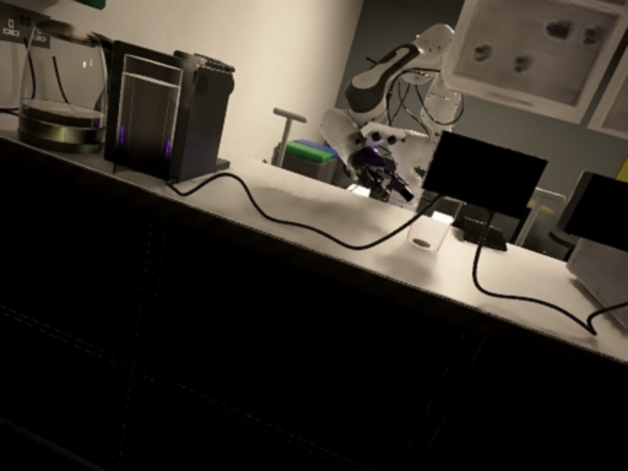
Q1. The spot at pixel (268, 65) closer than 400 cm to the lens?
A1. yes

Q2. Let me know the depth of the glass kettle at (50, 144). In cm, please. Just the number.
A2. 77.5

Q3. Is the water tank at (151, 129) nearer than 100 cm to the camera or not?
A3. yes

